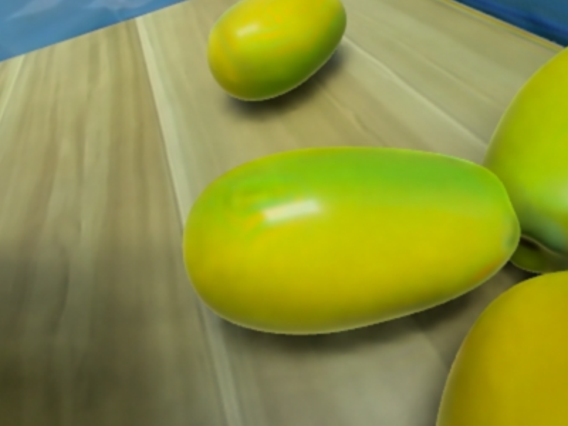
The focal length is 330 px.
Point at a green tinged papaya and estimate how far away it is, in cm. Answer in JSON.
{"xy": [288, 236], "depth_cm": 9.3}
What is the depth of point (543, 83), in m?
0.127
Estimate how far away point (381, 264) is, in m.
0.092
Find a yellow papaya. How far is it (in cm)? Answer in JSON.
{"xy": [266, 29], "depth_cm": 19.4}
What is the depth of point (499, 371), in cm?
7.1
